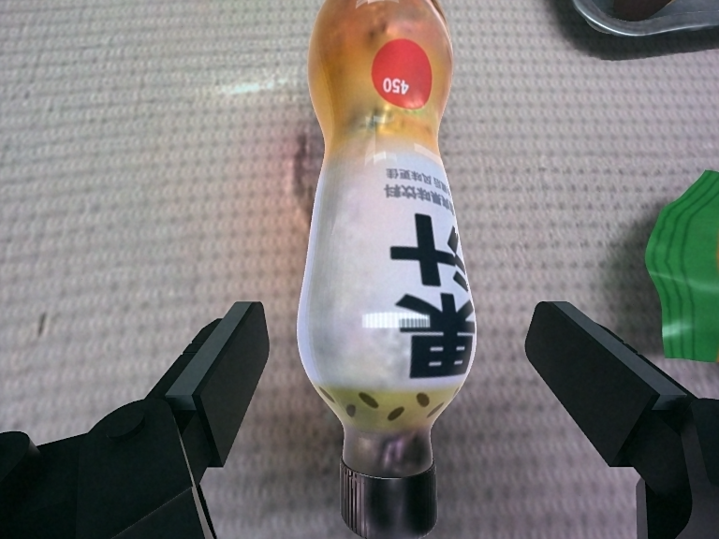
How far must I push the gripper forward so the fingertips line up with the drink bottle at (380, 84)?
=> 4.0cm
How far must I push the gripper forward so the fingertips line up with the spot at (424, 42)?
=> 5.0cm
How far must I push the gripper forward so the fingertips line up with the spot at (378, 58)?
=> 4.4cm
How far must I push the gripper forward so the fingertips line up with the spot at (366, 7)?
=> 5.1cm
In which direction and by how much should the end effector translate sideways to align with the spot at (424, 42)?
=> 1.2cm right
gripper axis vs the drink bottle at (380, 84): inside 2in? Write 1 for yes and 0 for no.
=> 0
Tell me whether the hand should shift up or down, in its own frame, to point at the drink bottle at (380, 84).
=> up
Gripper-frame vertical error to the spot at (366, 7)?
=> 9.7cm up
